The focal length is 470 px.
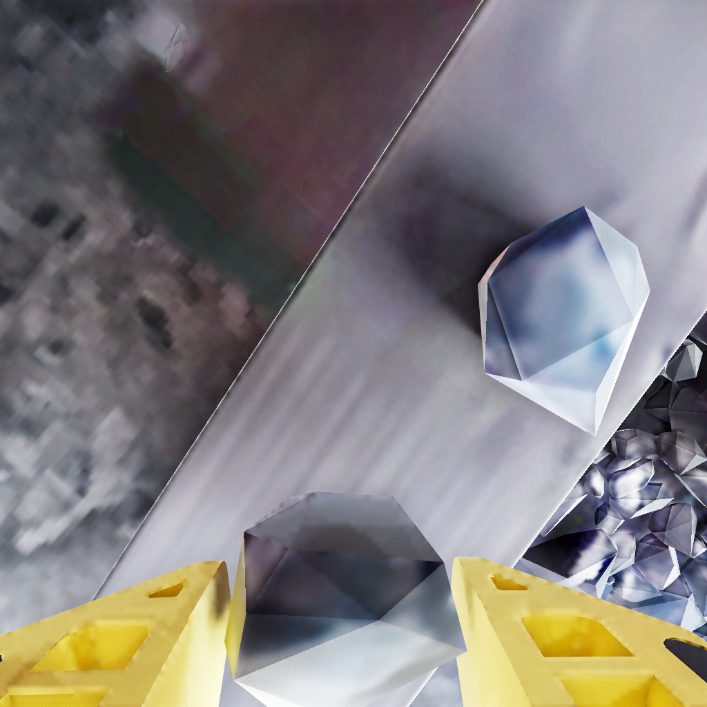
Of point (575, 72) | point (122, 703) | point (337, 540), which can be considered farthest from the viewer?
point (575, 72)

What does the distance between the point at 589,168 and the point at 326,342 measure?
0.220 ft

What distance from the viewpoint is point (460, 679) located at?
0.267 feet

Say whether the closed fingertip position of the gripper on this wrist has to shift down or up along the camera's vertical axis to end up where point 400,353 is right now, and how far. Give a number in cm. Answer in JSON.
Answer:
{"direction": "up", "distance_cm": 4.1}

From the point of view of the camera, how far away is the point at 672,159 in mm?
101

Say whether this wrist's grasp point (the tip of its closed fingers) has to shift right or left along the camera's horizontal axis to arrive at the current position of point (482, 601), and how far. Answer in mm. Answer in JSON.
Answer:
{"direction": "right", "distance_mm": 21}

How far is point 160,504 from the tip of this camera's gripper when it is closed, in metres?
0.048

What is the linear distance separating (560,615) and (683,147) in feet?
0.318

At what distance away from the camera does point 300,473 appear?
10.9 centimetres

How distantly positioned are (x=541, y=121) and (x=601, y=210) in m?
0.023

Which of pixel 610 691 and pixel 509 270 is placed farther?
pixel 509 270

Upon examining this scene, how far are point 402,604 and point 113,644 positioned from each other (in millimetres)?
40

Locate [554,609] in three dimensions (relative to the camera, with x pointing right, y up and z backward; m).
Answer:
(0.028, -0.035, -0.066)

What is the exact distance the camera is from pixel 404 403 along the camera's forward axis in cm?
10.7

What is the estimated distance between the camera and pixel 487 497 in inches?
4.33

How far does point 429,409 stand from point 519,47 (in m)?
0.078

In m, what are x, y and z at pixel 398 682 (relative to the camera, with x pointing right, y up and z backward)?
(0.007, -0.051, -0.074)

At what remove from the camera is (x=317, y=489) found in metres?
0.109

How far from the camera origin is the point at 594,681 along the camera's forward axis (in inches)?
2.05

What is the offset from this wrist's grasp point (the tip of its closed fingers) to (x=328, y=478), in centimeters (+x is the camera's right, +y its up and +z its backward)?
(-0.3, 1.2, -2.1)

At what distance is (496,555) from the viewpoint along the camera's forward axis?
0.112 meters

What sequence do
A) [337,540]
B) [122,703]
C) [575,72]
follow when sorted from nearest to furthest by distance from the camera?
[122,703] < [337,540] < [575,72]

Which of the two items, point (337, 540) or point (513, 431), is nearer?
point (337, 540)

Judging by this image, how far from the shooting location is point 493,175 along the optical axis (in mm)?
101

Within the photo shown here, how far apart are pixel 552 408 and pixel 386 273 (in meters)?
0.043

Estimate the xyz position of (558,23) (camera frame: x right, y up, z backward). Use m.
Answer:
(0.042, 0.068, -0.097)
